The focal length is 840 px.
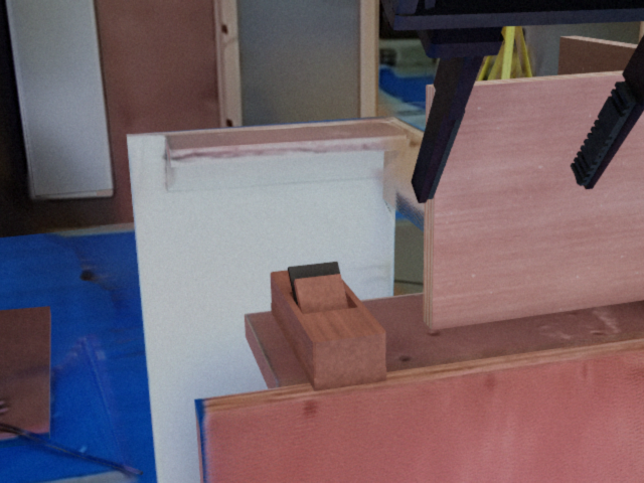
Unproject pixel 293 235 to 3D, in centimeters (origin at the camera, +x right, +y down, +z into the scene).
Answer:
(-4.0, -0.8, 117.1)

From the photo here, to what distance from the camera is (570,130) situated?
1.594 ft

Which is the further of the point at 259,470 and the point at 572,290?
the point at 572,290

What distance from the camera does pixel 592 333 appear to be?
0.495 meters

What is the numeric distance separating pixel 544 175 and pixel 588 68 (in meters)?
0.218

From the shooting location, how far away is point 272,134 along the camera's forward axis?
1.071m

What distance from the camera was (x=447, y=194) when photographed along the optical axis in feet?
1.567

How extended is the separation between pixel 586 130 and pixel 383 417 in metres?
0.204

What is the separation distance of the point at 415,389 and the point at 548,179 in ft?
0.496

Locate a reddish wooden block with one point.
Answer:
(317, 339)

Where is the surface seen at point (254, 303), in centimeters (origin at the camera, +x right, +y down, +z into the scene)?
(-9.7, 8.8, 118.6)

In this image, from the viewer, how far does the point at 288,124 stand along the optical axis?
1.126 meters

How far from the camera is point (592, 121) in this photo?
0.488 meters

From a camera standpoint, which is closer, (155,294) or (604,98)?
(604,98)

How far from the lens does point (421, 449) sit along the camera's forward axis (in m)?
0.452

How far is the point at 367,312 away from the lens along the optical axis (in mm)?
459

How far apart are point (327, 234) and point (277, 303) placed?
682 mm

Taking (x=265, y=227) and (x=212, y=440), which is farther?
(x=265, y=227)
